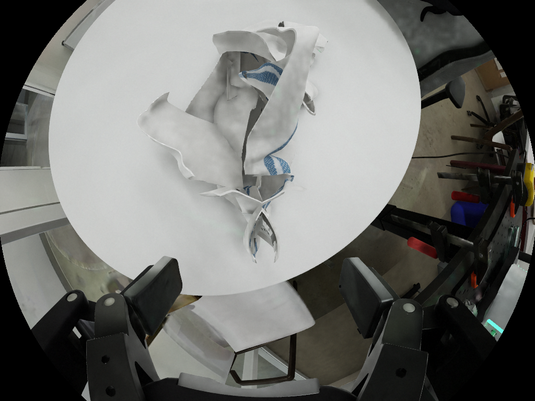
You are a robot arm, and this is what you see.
Q1. Robot, how far up or down in your own frame do you need to shift to line up with the white cloth @ (218, 120), in metres?
A1. 0.108 m up.

Q2. What horizontal-and-vertical displacement aligns the gripper with pixel (262, 174), in metres?
A2. 0.000 m right and 0.046 m up.

Q3. Give the sideways, vertical and forward/back distances from the fingertips to pixel (131, 55). [metres]
A3. 0.257 m left, 0.286 m up and 0.168 m forward.

Q4. How far is pixel (123, 172) from where the fingertips are, in metres?
A4. 0.279 m.

Q5. How far ahead of the fingertips, along the gripper's axis, is the white cloth @ (218, 120), in metres?
A5. 0.132 m.

Q6. How far in the gripper's pointing direction does pixel (262, 174) lie beyond the fingertips, in metres?
A6. 0.042 m.

